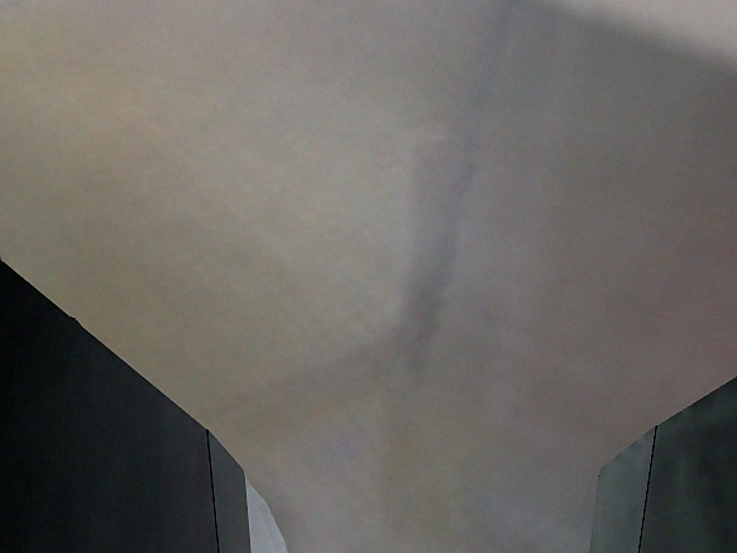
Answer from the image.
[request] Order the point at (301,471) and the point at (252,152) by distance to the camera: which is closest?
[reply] the point at (301,471)
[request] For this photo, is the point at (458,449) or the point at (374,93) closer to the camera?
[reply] the point at (458,449)
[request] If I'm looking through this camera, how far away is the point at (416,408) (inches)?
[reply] 5.2 in
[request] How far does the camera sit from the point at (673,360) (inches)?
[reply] 5.5 in
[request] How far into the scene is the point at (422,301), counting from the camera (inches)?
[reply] 5.6 in
